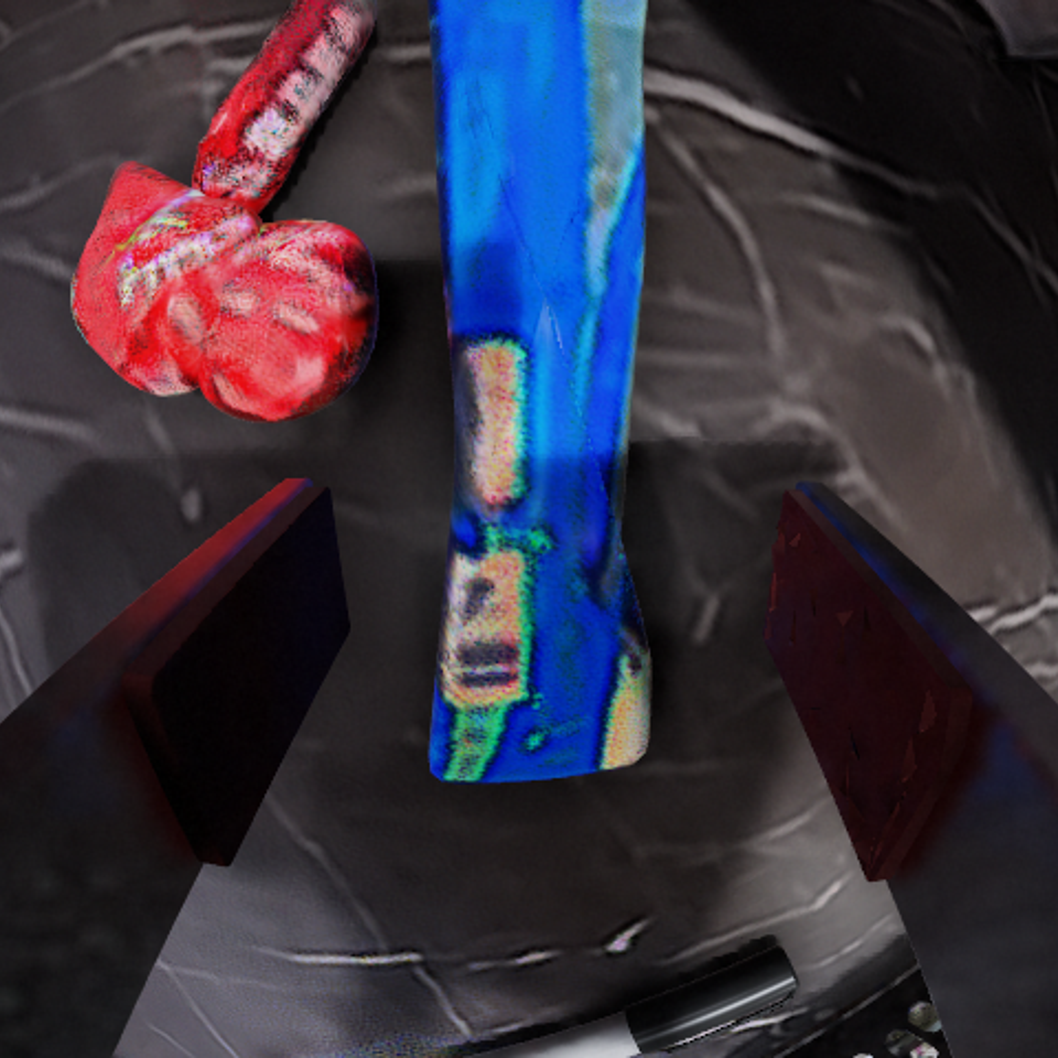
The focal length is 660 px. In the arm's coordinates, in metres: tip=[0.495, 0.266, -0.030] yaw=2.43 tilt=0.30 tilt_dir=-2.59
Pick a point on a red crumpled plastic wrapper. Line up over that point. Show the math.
Red crumpled plastic wrapper: at (144, 281)
Going straight down, the gripper lands at: (542, 539)
Error right in the image ≈ -0.069 m
Error up in the image ≈ 0.046 m
Image right, in the arm's axes = (cos(yaw), sin(yaw)) = (cos(2.43), sin(2.43)) = (-0.757, 0.653)
Image up, in the arm's axes = (-sin(yaw), cos(yaw)) = (-0.653, -0.757)
Move = error right * image right + error up * image up = -0.069 * (-0.757, 0.653) + 0.046 * (-0.653, -0.757) = (0.022, -0.080) m
New position = tip + move = (0.495, 0.266) + (0.022, -0.080) = (0.517, 0.186) m
Distance to move = sqrt(0.022^2 + (-0.080)^2) = 0.083 m
Lined up before the move (within 0.02 m)? 0.083 >= 0.02, so no
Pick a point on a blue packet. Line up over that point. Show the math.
Blue packet: at (558, 150)
Going straight down, the gripper lands at: (542, 539)
Error right in the image ≈ 0.003 m
Error up in the image ≈ 0.065 m
Image right, in the arm's axes = (cos(yaw), sin(yaw)) = (cos(2.43), sin(2.43)) = (-0.757, 0.653)
Image up, in the arm's axes = (-sin(yaw), cos(yaw)) = (-0.653, -0.757)
Move = error right * image right + error up * image up = 0.003 * (-0.757, 0.653) + 0.065 * (-0.653, -0.757) = (-0.045, -0.047) m
New position = tip + move = (0.495, 0.266) + (-0.045, -0.047) = (0.450, 0.219) m
Distance to move = sqrt((-0.045)^2 + (-0.047)^2) = 0.065 m
Lined up before the move (within 0.02 m)? 0.065 >= 0.02, so no
